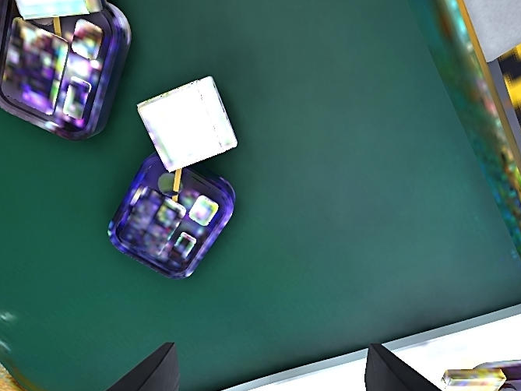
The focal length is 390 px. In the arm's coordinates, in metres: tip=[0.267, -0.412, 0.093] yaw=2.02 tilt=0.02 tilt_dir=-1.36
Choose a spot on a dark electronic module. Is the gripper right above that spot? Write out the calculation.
Dark electronic module: at (53, 37)
Where the gripper would land: (272, 249)
Offset right in the picture ≈ -0.074 m
Offset up in the picture ≈ 0.087 m
Picture right, in the arm's axes = (cos(yaw), sin(yaw)) = (cos(2.02), sin(2.02)) = (-0.434, 0.901)
Picture up, in the arm's axes = (-sin(yaw), cos(yaw)) = (-0.901, -0.434)
Move = offset right × picture right + offset up × picture up = -0.074 × (-0.434, 0.901) + 0.087 × (-0.901, -0.434) = (-0.046, -0.104) m
Goal = tip + move = (0.267, -0.412) + (-0.046, -0.104) = (0.221, -0.516) m
Length of the move = √((-0.046)² + (-0.104)²) = 0.114 m
Lined up (within 0.02 m)? 0.114 ≥ 0.02, so no
